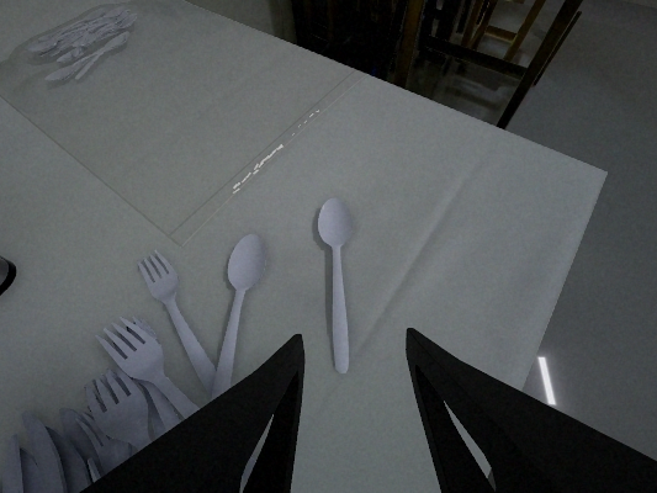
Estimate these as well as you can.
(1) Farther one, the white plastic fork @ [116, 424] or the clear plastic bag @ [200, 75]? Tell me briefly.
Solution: It's the clear plastic bag.
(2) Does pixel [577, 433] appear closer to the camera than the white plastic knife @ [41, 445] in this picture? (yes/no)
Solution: yes
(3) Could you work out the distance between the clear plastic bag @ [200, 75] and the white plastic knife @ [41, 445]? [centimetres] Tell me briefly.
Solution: 40.1 cm or so.
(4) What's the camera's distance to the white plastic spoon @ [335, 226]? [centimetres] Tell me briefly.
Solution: About 24.0 cm from the camera.
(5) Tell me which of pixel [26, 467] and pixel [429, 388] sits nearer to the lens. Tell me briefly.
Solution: Pixel [429, 388].
